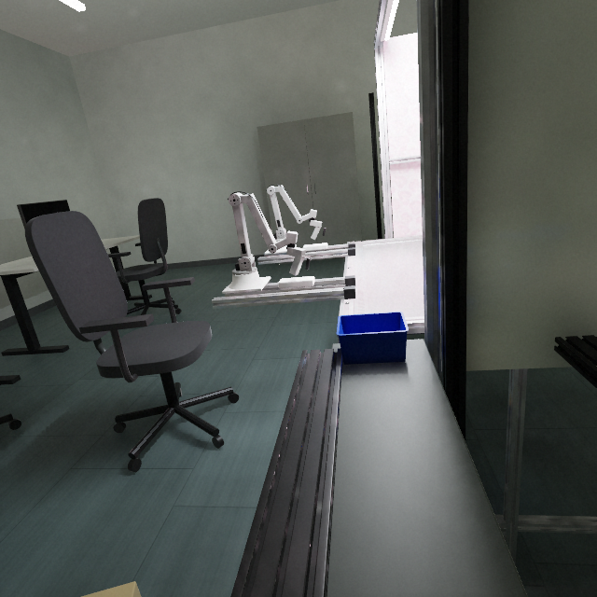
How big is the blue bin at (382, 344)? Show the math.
Actual size ≈ 13.5 cm
Opposite edges: (339, 339), (406, 336)
Apparent size = √((406 − 339)² + (339 − 336)²) = 67 px
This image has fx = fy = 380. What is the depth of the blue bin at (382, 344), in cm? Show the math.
Depth = focal length × actual size / apparent size = 380 × 13.5 / 67 = 76.6 cm
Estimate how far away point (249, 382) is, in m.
2.30
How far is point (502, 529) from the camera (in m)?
1.07
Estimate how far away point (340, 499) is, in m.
0.48
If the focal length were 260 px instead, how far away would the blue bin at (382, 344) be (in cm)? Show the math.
Depth = focal length × actual size / apparent size = 260 × 13.5 / 67 = 52.4 cm
